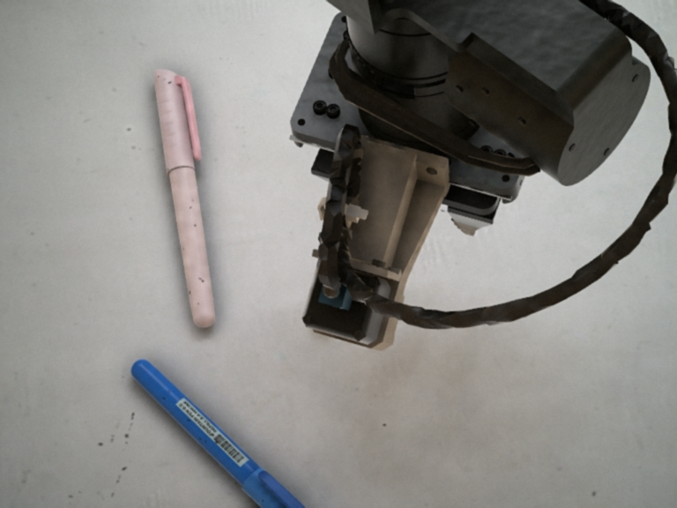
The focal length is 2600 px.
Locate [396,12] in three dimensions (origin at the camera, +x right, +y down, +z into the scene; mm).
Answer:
(22, -92, 994)

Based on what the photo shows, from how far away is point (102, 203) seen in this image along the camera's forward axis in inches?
49.76

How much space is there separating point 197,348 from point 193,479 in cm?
6.5

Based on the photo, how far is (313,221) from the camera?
1.256m

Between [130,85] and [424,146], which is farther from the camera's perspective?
[130,85]

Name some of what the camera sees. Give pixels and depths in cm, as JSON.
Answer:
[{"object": "blue pen cap", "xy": [259, 488], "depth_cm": 118.9}, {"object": "pink pen cap", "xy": [167, 114], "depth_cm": 126.6}, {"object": "pale pink pen", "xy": [185, 179], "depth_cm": 125.3}]

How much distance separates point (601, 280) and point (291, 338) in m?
0.150

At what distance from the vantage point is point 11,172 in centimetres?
127.2

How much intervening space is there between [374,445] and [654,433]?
13.0 centimetres

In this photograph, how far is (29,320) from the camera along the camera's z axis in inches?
48.86

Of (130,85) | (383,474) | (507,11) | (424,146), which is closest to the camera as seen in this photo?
(507,11)

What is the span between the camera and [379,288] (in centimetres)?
107.3

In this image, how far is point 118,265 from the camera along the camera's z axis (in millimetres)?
1251

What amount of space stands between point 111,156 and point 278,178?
0.273 feet

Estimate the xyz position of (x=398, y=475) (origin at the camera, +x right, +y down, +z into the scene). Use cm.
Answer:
(2.8, 10.3, 120.4)

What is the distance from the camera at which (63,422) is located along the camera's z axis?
4.004 feet

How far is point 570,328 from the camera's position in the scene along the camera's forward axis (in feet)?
4.033
